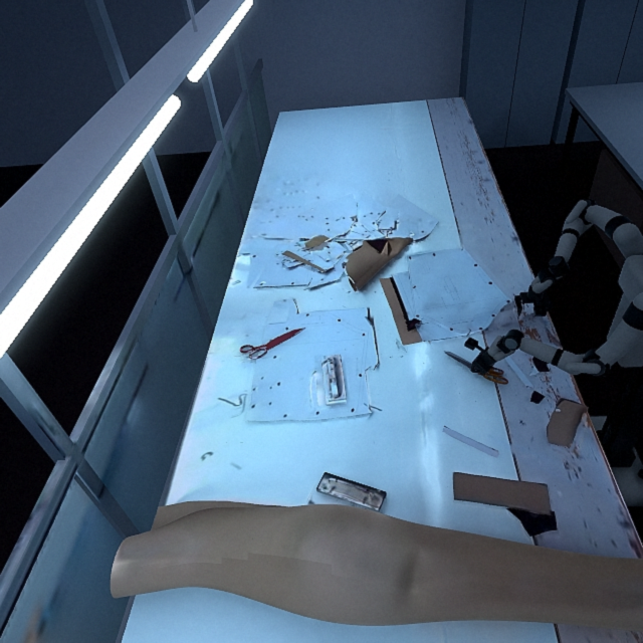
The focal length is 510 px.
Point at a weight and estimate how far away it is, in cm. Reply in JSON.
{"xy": [364, 497], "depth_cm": 173.6}
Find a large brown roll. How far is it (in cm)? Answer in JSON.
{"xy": [235, 549], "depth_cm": 149.2}
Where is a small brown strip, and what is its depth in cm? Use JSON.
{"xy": [483, 490], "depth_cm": 172.9}
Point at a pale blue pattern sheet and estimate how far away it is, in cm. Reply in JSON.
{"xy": [423, 292], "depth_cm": 251.5}
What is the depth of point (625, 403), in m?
2.16
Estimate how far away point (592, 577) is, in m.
1.36
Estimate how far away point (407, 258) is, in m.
2.73
